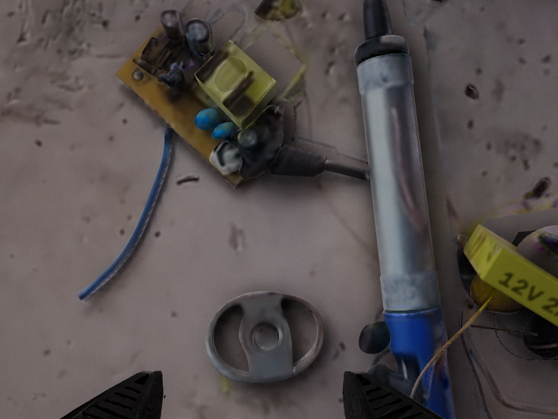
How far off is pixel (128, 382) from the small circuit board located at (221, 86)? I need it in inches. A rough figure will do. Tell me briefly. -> The distance separating the small circuit board located at (221, 86) and pixel (128, 382) is roughly 4 in.
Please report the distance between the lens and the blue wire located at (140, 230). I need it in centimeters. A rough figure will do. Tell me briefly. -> The blue wire located at (140, 230) is at a depth of 19 cm.
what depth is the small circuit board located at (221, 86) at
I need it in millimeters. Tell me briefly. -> The distance between the lens and the small circuit board located at (221, 86) is 178 mm.
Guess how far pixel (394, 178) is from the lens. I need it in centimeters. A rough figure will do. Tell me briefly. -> Pixel (394, 178) is at a depth of 18 cm.
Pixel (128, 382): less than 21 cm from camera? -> yes
